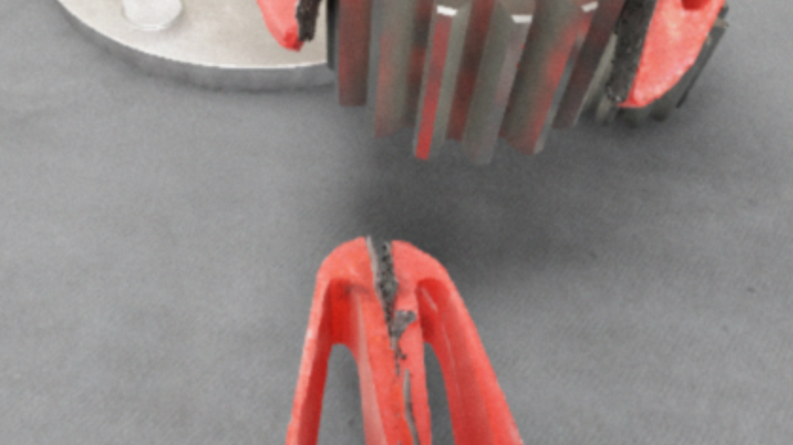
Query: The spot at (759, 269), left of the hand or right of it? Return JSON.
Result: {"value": "right"}
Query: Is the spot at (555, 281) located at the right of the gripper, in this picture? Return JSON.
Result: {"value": true}
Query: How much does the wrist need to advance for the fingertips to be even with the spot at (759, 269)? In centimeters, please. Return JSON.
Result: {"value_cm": 3.3}
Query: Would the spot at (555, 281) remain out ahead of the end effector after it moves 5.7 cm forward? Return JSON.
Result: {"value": false}
